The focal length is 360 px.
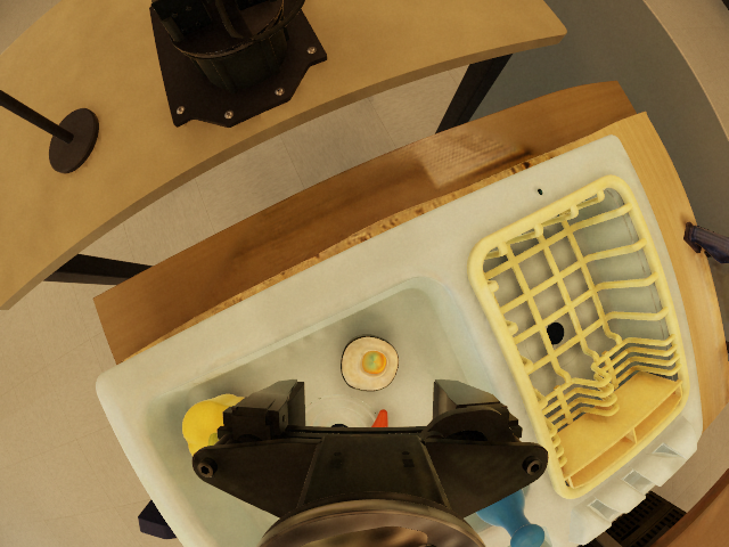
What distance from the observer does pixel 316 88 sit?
0.963 ft

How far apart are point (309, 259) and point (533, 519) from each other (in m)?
0.24

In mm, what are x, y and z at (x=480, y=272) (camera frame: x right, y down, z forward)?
(59, 0, 177)

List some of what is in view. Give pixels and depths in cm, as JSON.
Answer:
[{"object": "yellow dish rack", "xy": [601, 445], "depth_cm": 17.9}]

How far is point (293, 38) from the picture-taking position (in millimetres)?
290

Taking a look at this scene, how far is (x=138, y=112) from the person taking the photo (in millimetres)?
288

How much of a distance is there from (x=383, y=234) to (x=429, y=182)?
12.1 centimetres

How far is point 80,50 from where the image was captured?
0.29 meters

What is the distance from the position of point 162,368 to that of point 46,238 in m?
0.27

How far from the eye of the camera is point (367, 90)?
30.2cm

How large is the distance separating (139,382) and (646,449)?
34.3cm

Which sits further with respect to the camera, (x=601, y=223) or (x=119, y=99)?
(x=119, y=99)

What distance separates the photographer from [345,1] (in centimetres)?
30.1

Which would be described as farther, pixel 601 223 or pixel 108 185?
pixel 108 185

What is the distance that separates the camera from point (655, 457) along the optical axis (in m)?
0.17

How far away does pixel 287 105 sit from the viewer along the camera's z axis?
0.957 feet

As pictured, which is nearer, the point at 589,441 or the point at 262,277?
the point at 589,441

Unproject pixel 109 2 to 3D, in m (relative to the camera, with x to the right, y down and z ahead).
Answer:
(-0.345, -0.366, 0.297)
